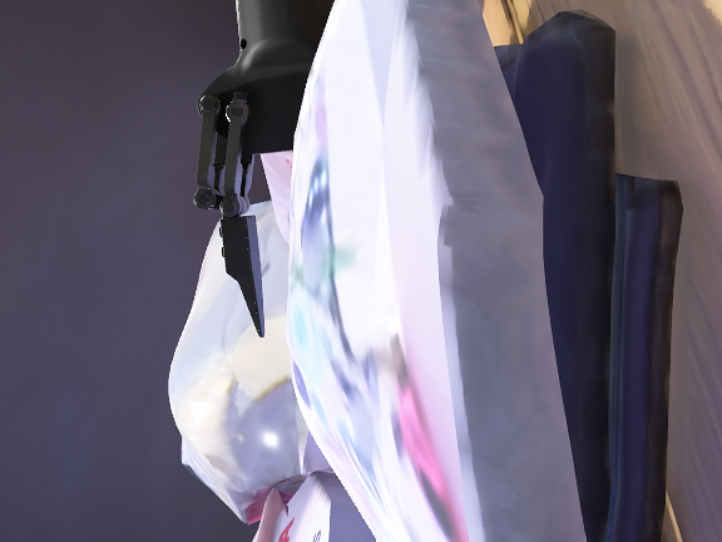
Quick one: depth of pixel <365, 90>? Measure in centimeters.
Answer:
Approximately 39.1 centimeters.
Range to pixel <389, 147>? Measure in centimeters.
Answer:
Approximately 36.2 centimeters.
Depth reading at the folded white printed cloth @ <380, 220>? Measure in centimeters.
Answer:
Approximately 37.8 centimeters.
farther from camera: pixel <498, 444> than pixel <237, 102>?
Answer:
No.
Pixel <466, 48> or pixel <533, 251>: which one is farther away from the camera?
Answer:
Pixel <466, 48>.
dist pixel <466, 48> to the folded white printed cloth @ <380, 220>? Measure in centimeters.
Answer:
Approximately 7.7 centimeters.
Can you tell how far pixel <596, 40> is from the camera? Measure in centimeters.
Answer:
Approximately 34.5 centimeters.
